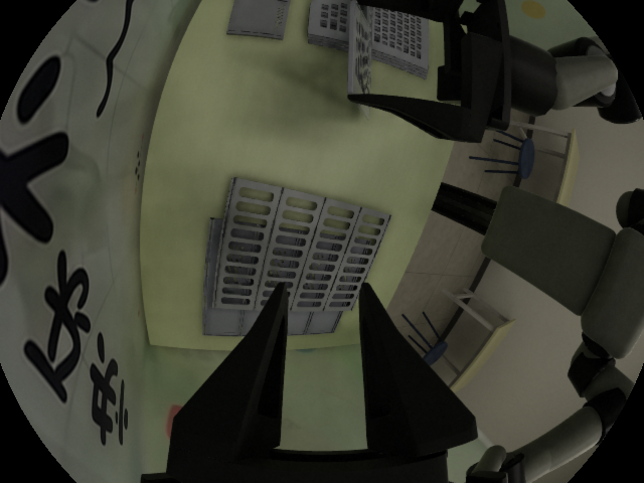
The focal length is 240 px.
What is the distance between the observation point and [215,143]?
31.1 centimetres

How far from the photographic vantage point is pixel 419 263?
1.793 metres

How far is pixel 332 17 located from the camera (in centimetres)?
26.7

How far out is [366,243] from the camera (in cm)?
49.7

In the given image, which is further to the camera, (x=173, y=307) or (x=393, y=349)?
(x=173, y=307)

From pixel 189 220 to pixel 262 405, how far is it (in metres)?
0.335

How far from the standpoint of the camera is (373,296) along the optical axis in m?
0.095

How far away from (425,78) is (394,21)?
0.139m

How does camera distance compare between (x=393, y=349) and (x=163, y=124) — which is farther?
(x=163, y=124)

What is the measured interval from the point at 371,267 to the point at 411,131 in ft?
1.032

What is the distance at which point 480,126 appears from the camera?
104 mm

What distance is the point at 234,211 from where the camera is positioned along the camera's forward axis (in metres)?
0.354

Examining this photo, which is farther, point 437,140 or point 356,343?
point 356,343

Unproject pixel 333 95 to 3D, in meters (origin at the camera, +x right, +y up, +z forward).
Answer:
(0.019, 0.245, 0.345)

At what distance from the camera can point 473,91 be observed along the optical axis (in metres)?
0.094

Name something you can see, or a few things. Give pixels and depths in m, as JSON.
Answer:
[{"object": "grey slotted panel", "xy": [308, 253], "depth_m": 0.441}]

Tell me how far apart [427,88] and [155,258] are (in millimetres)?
628

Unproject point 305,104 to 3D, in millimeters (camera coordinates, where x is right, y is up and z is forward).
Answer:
(-27, 220, 337)
